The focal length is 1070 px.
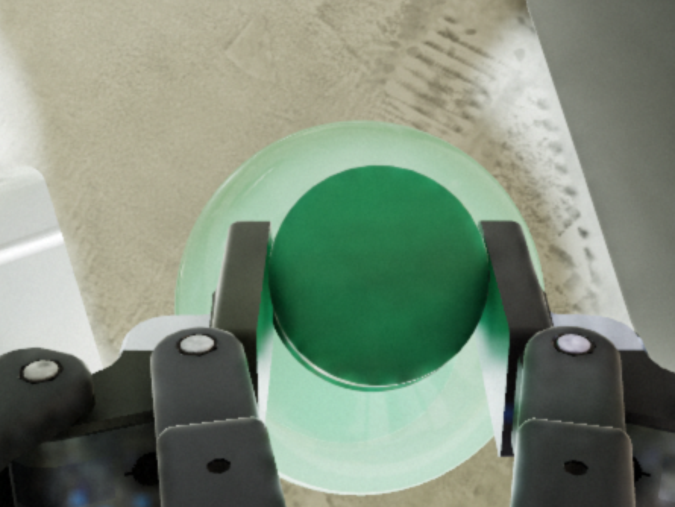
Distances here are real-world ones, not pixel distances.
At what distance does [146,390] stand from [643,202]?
0.825 ft

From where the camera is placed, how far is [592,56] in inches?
14.10

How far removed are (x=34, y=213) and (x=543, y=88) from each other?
25.3 cm

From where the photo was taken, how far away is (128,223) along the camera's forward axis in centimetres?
42.1

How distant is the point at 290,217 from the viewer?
165mm

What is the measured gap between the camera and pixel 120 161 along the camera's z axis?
42.4 centimetres

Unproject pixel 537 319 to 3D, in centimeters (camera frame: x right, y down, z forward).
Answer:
(2.8, 0.9, 14.8)

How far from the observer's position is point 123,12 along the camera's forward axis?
429mm

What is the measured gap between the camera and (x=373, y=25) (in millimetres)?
429

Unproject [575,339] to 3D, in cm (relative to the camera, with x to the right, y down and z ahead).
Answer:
(3.0, 1.1, 13.8)

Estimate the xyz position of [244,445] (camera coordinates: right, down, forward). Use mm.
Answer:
(-10, 20, 113)

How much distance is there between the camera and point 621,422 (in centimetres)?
12.4

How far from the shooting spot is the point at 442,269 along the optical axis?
16.4cm

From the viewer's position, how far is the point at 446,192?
16.6 centimetres

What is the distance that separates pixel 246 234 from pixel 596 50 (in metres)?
0.22
